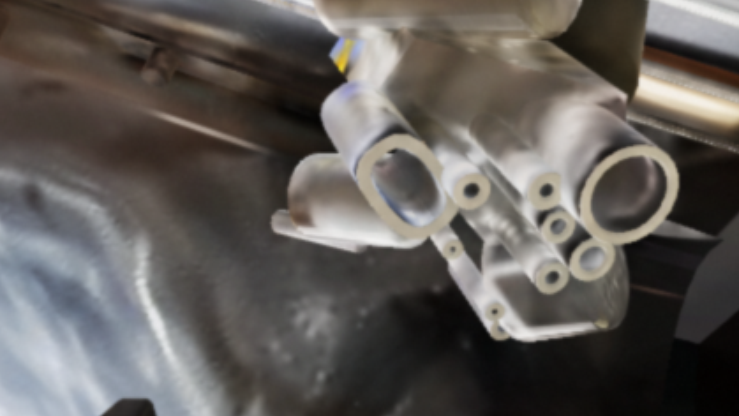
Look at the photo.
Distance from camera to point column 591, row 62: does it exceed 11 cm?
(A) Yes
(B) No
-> A
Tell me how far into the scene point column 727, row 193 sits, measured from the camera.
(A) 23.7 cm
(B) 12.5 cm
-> A
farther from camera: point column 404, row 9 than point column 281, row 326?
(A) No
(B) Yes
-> A
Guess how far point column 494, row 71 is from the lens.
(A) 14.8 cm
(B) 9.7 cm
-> A
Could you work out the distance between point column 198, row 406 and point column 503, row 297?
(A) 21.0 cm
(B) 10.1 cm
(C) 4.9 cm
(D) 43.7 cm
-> B
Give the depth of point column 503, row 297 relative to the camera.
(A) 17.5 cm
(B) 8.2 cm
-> A
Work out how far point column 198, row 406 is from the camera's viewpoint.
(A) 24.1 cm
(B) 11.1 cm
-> A
